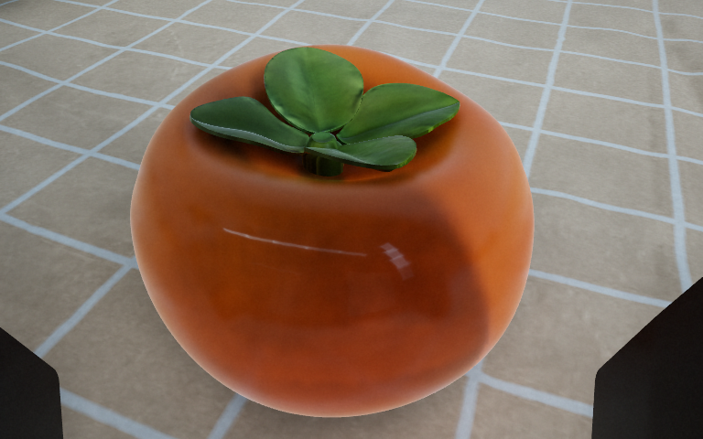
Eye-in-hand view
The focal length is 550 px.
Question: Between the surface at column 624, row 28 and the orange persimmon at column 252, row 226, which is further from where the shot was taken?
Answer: Out of the orange persimmon at column 252, row 226 and the surface at column 624, row 28, the one further from the camera is the surface at column 624, row 28.

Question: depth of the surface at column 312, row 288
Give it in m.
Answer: From the lens, the surface at column 312, row 288 is about 0.077 metres away.

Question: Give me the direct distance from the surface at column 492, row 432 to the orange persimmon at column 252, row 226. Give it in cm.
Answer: The actual distance between the surface at column 492, row 432 and the orange persimmon at column 252, row 226 is close to 7.1 centimetres.

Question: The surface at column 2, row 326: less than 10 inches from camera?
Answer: Yep.

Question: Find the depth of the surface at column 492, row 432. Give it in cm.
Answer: In this image, the depth of the surface at column 492, row 432 is roughly 11.4 centimetres.

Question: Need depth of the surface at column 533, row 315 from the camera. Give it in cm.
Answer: The surface at column 533, row 315 lies at roughly 13.9 centimetres from the camera.

